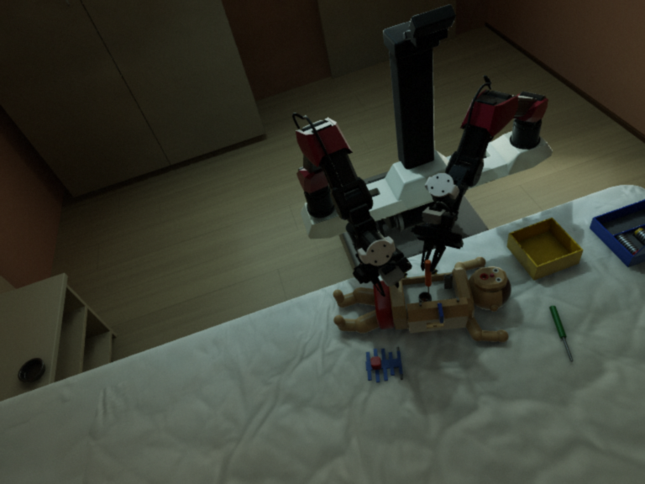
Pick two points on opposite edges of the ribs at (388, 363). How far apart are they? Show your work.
Actual span ≈ 8.5 cm
Edge pixels: (366, 366), (401, 362)
Apparent span = √((401 − 366)² + (366 − 362)²) = 35 px
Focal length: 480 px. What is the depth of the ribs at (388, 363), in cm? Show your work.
Depth = focal length × actual span / apparent span = 480 × 8.5 / 35 = 116.6 cm
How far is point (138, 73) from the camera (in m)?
2.422
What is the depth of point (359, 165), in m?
2.570
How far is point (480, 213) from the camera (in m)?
2.183
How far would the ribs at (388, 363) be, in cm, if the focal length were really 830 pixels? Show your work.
Depth = focal length × actual span / apparent span = 830 × 8.5 / 35 = 201.6 cm
